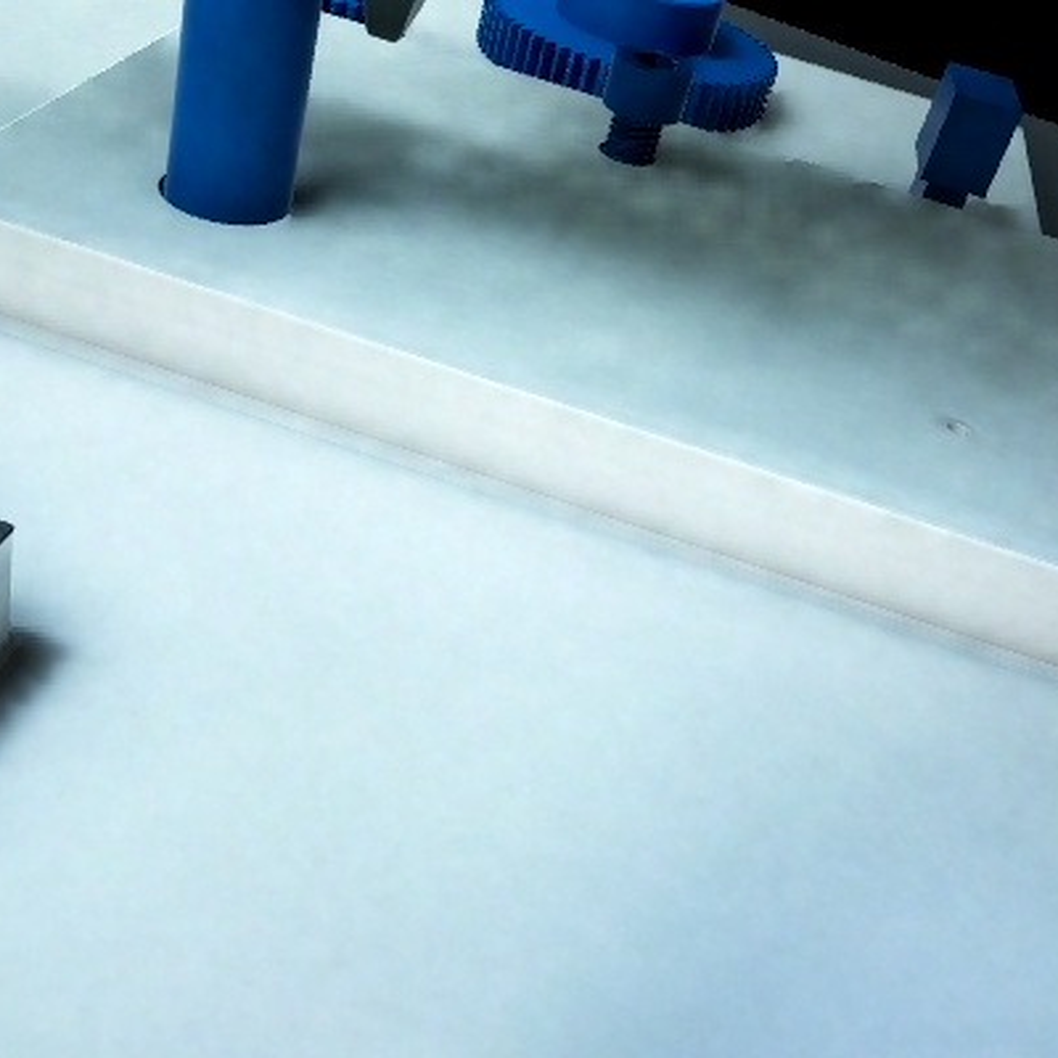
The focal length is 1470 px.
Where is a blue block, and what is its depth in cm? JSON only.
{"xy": [948, 141], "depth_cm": 25.9}
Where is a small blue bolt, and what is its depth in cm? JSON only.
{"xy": [636, 83], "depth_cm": 21.9}
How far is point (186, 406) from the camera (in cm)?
17.1
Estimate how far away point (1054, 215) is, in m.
0.316
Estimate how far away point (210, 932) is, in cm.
11.3
